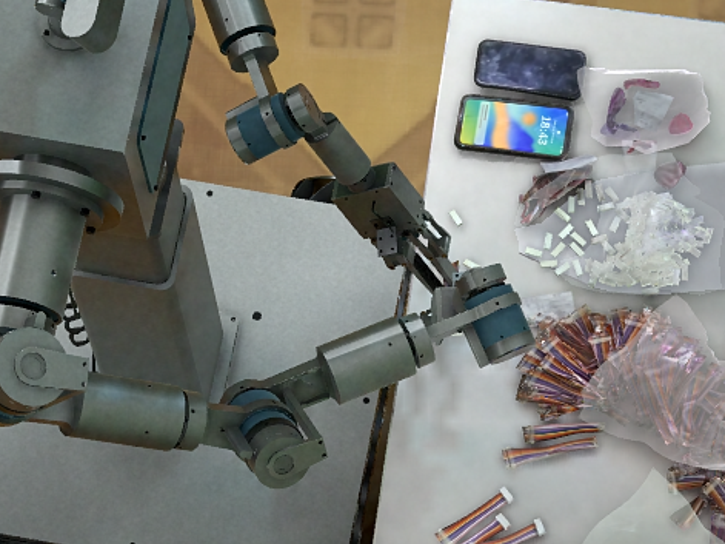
camera depth of the black phone at pixel [499, 56] - 459 centimetres
the point at [287, 332] observed depth - 496 centimetres
the point at [177, 329] depth - 454 centimetres
